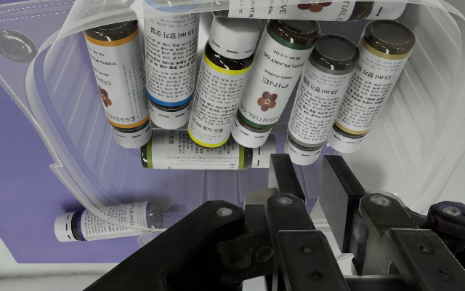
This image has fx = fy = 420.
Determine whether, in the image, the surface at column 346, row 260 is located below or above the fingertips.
Below.
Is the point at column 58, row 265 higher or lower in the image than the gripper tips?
Lower.
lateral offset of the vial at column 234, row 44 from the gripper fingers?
2.8 centimeters left.
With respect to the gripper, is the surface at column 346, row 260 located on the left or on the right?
Right.
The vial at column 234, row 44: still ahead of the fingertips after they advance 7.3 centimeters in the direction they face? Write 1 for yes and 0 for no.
0
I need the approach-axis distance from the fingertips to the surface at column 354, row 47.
4.8 centimeters.
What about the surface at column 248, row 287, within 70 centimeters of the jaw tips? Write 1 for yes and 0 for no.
1
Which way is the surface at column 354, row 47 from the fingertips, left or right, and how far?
2.9 centimeters right.
